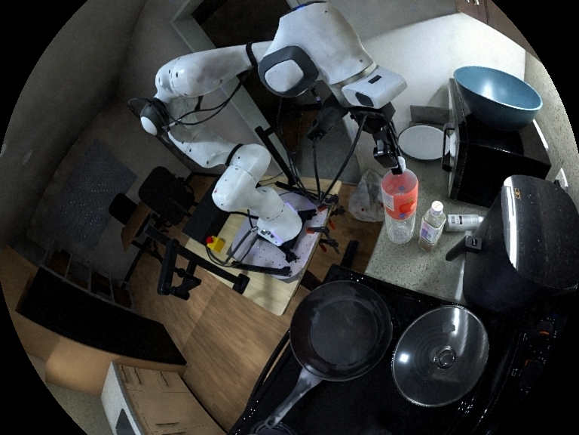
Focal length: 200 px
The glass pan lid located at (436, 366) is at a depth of 11.6 inches.
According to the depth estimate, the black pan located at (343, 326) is 19.4 inches from the camera.
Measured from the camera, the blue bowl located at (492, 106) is 10.1 inches away.
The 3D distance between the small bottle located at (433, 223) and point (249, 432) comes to 33.4 inches.
